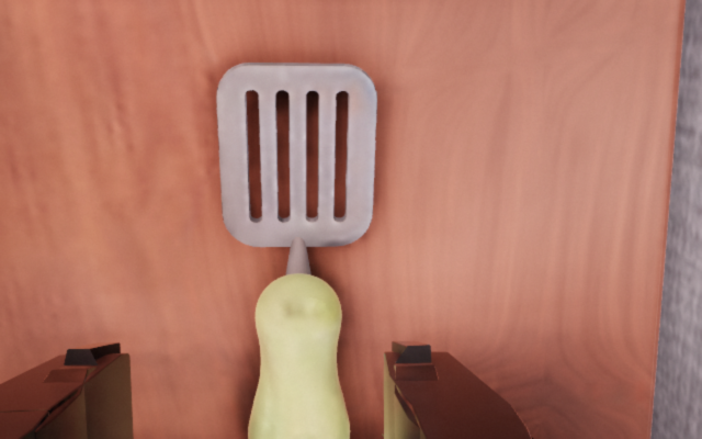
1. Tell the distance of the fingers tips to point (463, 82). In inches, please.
3.2 in
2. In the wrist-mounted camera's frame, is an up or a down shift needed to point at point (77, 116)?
up
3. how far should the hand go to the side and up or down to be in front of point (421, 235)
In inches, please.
1.3 in to the right, 1.1 in up
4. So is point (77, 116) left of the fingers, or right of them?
left
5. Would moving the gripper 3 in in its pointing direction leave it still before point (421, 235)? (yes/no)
no
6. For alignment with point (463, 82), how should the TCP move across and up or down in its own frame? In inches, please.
1.6 in to the right, 2.4 in up
